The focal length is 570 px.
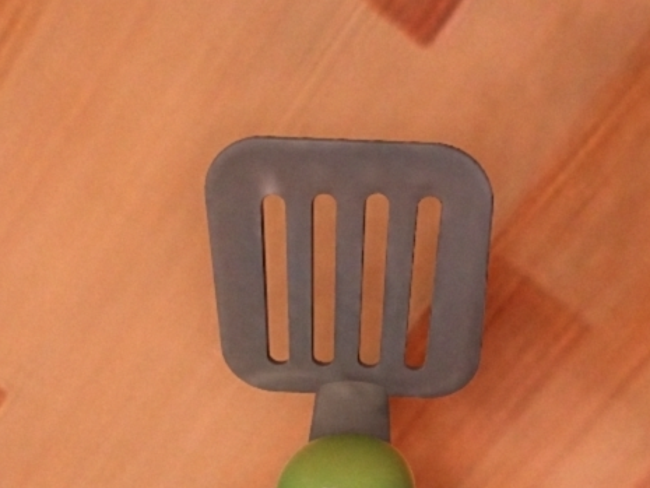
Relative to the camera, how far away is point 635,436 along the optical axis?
112mm

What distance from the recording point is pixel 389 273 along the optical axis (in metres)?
0.071

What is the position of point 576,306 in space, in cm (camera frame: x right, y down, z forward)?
(5.2, 1.3, 10.9)

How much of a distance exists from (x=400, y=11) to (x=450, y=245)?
55 mm

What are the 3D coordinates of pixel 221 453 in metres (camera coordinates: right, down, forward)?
(-0.020, 0.045, 0.127)

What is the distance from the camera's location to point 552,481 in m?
0.117

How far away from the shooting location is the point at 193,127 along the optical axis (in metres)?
0.114

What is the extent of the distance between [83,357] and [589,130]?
4.40 inches

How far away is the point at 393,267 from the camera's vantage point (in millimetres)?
71

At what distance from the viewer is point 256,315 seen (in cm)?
7.7

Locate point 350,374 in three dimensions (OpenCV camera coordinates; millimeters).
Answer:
(5, 18, 79)

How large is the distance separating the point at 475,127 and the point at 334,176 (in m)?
0.050

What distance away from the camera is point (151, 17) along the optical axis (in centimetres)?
11.1

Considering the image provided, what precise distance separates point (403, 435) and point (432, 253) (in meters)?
0.040

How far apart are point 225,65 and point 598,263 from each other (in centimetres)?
8.2

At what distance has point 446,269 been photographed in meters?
0.069

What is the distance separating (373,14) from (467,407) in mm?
80

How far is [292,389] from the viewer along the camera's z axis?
8.1cm
